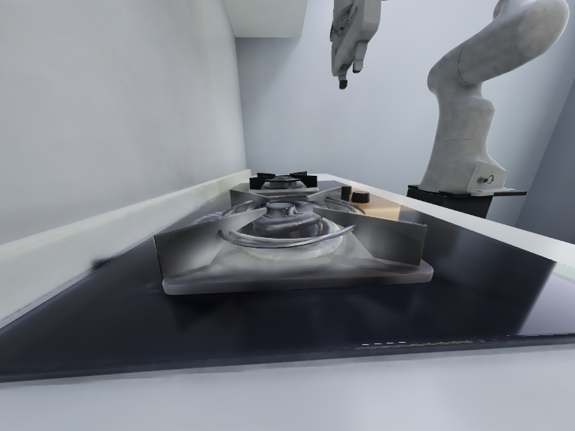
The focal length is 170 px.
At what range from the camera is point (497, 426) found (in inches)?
2.74

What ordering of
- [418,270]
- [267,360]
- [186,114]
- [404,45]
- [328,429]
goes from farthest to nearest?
[404,45] > [186,114] > [418,270] > [267,360] > [328,429]

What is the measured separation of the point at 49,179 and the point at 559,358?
0.406m

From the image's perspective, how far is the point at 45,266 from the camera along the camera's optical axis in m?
0.144

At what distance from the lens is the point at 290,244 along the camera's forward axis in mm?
132

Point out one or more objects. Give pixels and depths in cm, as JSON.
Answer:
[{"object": "stove", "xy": [372, 234], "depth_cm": 16.0}]

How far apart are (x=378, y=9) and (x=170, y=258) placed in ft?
1.723

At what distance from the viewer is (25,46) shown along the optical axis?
16.0 centimetres

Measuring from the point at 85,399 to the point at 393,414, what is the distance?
0.138 metres

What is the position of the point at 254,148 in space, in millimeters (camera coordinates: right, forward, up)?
(-227, 1208, 467)

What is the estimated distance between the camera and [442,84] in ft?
1.587

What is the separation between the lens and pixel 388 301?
0.120 m

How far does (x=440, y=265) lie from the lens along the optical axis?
0.523ft

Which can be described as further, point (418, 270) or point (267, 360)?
point (418, 270)

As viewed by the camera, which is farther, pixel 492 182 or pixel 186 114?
pixel 492 182

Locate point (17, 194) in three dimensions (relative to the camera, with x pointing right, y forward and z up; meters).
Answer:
(-0.236, 0.152, 0.019)

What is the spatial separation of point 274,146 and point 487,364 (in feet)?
4.157

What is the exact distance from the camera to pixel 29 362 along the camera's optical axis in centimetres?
8.8
